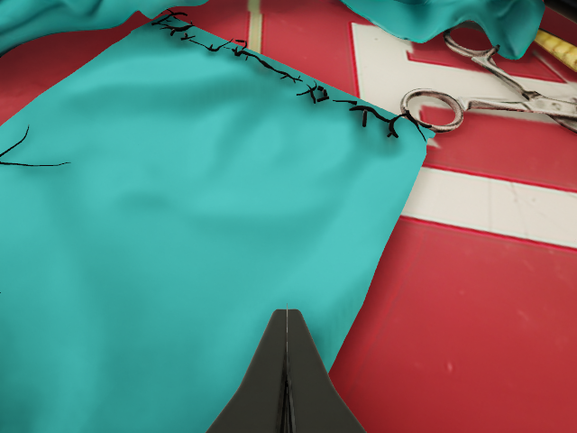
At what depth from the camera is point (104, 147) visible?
0.15m

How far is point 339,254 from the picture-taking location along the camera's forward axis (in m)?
0.13

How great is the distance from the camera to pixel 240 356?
113 mm

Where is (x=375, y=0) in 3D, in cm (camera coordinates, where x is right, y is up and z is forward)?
(4.1, 10.2, 19.5)

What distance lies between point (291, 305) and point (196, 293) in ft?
0.09

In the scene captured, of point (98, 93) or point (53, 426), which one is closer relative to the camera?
point (53, 426)

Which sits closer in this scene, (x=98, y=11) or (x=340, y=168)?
(x=340, y=168)

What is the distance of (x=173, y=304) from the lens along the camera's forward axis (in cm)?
12.2

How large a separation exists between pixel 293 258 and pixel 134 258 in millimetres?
49

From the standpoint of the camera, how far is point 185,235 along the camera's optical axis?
0.13 meters

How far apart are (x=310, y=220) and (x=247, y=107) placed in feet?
0.17

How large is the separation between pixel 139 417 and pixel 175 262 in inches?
1.72

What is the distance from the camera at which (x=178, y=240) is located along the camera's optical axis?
13.2 cm

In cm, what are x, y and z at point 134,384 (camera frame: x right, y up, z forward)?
(-4.1, -4.5, 10.9)

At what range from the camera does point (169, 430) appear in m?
0.10

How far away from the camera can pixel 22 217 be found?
134 millimetres

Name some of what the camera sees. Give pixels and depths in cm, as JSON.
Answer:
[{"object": "silver scissors", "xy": [568, 112], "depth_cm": 15.8}]

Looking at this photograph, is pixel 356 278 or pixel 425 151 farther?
pixel 425 151
